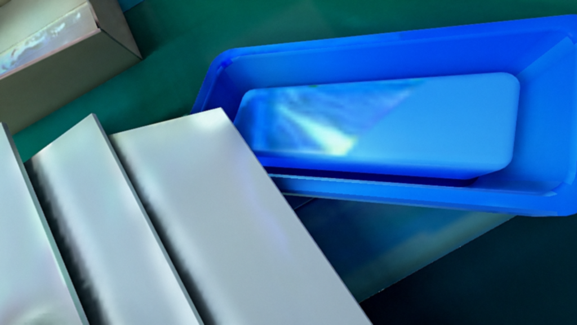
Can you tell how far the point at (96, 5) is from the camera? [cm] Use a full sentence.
The distance from the camera to the point at (96, 5) comes out to 21.0 cm.
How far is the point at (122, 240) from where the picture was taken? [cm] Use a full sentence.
The distance between the lens and the point at (122, 240) is 13.8 cm.
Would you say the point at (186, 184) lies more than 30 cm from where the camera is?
nope
